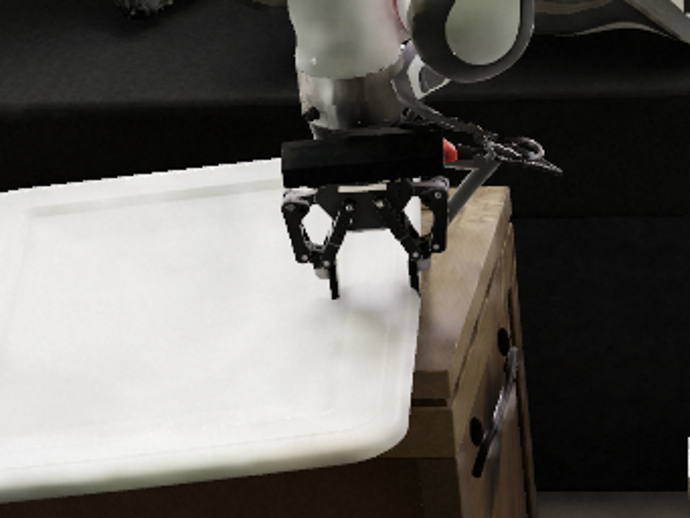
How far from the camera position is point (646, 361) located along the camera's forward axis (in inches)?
164.44

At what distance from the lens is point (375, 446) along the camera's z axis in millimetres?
3437

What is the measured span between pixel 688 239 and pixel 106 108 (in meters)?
0.563

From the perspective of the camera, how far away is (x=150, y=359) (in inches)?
144.06

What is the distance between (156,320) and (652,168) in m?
0.560

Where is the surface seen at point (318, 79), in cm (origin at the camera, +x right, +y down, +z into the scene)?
(-2.1, -14.6, 356.7)

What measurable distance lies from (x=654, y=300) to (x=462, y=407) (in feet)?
1.724

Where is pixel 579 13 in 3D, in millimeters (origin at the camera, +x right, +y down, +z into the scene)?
(216, -226, 4022)

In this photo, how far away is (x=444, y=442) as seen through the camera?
363.2 cm

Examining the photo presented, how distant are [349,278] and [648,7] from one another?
480 mm

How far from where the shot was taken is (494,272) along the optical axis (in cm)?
385.1

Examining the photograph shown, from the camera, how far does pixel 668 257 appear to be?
412.3cm

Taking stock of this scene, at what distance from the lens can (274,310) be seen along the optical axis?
3.697 meters

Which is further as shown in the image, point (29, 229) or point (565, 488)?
point (565, 488)

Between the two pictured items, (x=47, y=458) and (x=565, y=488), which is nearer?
(x=47, y=458)

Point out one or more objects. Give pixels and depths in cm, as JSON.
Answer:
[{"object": "white rectangular slab", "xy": [193, 318], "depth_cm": 371.8}]

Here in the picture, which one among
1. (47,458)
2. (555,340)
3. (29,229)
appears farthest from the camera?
(555,340)

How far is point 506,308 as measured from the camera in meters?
3.935
